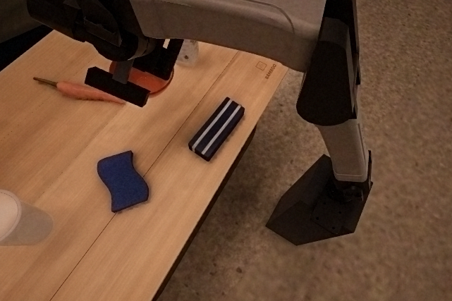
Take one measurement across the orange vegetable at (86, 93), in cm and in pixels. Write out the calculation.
True size ≈ 18.7 cm
Opposite edges: (45, 83), (124, 102)
Apparent size = √((124 - 45)² + (102 - 83)²) = 81 px
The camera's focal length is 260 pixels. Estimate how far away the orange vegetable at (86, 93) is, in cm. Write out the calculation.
Depth = focal length × true size / apparent size = 260 × 18.7 / 81 = 60.0 cm
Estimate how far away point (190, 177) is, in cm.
58.3
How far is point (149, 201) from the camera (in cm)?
55.0
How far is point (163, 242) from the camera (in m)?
0.52
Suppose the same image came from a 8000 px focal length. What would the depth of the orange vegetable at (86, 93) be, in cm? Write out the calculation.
Depth = focal length × true size / apparent size = 8000 × 18.7 / 81 = 1846.9 cm
